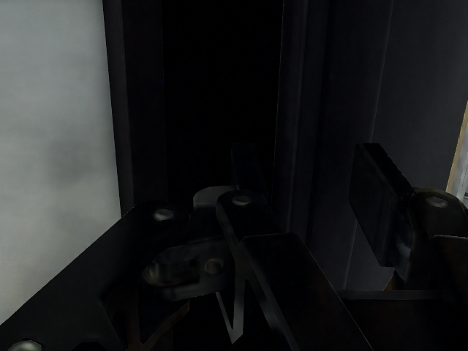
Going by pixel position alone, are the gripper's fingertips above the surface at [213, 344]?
Yes.
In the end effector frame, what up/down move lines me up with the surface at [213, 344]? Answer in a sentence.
Moving 14.1 centimeters down aligns it.
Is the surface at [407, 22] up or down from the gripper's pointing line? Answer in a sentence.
You'd move up.
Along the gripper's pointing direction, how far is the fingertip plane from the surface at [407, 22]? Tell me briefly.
7.0 centimeters more.
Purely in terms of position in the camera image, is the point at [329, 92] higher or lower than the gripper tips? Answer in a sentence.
In the camera image, the point at [329, 92] appears higher than the gripper tips.
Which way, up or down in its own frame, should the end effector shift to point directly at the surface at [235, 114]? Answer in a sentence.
You'd move down.
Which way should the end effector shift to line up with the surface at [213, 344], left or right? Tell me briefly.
left
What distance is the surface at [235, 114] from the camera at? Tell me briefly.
Approximately 54.8 centimeters.
